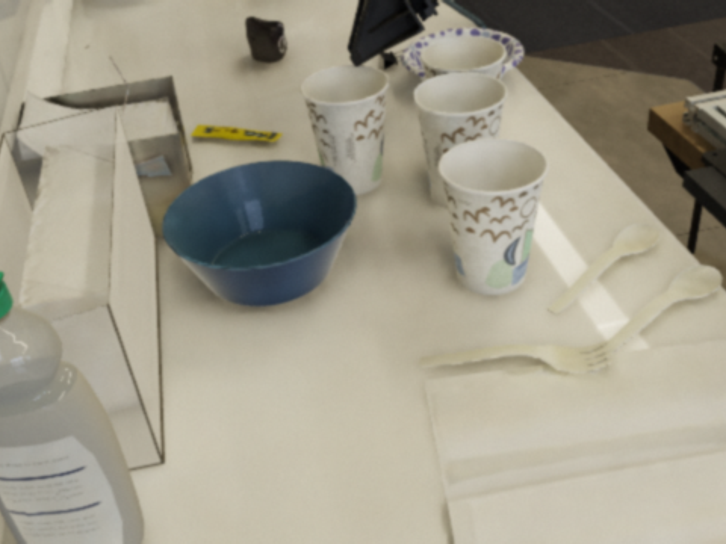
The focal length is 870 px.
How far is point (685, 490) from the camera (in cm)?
56.8
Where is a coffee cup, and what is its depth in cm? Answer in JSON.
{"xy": [350, 138], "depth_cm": 86.2}
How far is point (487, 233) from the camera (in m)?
0.71
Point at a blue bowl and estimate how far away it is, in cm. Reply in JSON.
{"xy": [245, 210], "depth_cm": 86.0}
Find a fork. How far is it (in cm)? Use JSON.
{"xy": [548, 354], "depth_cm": 68.0}
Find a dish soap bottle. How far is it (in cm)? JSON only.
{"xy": [11, 374], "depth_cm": 46.8}
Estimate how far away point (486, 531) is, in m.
0.56
